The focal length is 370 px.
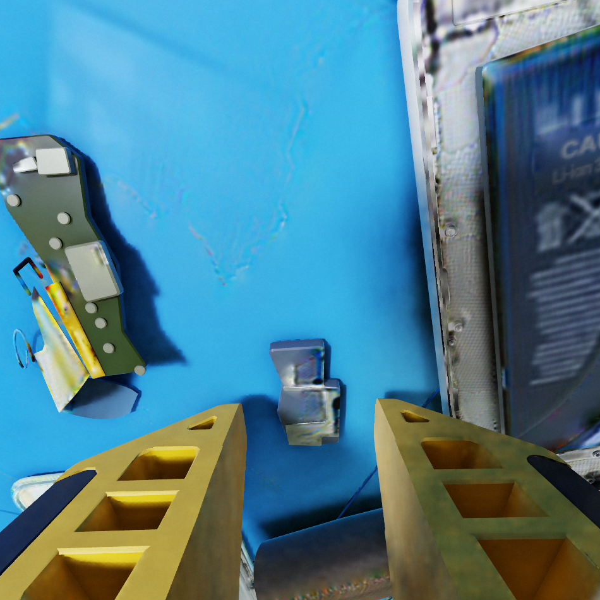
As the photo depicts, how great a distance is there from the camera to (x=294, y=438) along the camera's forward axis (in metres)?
0.101

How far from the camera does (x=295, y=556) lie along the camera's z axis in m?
0.116

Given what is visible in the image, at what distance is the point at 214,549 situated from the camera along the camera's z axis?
58mm

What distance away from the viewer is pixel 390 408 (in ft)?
0.268

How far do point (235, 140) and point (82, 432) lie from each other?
0.093m

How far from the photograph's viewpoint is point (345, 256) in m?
0.080

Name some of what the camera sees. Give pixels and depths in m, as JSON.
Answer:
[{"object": "black phone battery", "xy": [598, 246], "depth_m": 0.071}, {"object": "brown cylinder", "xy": [316, 576], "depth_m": 0.111}, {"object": "small grey electronic component", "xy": [318, 403], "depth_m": 0.095}]

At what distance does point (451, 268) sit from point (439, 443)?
0.115ft

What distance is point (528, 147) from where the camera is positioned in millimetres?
63

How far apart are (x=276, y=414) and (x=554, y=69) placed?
93 mm

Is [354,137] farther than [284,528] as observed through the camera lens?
No

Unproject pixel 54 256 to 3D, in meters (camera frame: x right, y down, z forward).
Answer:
(-0.048, -0.008, 0.073)

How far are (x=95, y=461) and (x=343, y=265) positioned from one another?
6.0 centimetres

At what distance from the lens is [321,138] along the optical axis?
0.226 feet

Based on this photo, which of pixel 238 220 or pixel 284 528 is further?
pixel 284 528

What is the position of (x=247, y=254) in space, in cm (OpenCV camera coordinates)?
(-1.1, -1.0, 8.0)

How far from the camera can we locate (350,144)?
0.228 feet
